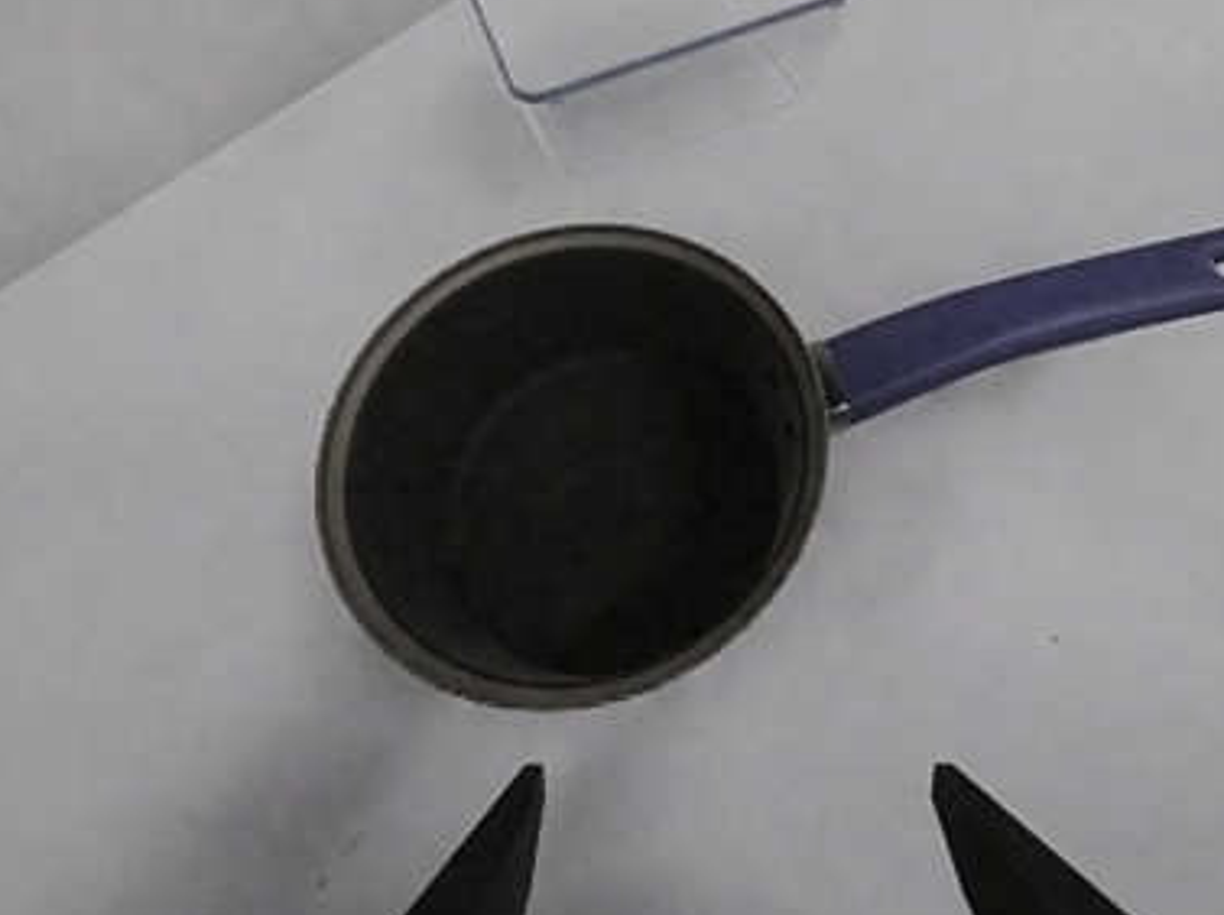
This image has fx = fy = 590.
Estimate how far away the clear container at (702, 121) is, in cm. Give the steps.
True span ≈ 17.7 cm
Opposite edges: (545, 150), (820, 83)
Span in pixels = √((820 - 545)² + (150 - 83)²) = 283 px
Distance = focal length · true span / span in pixels = 590 · 17.7 / 283 = 36.9 cm
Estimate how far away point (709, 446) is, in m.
0.285
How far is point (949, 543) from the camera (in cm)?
26.0
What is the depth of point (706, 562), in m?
0.261
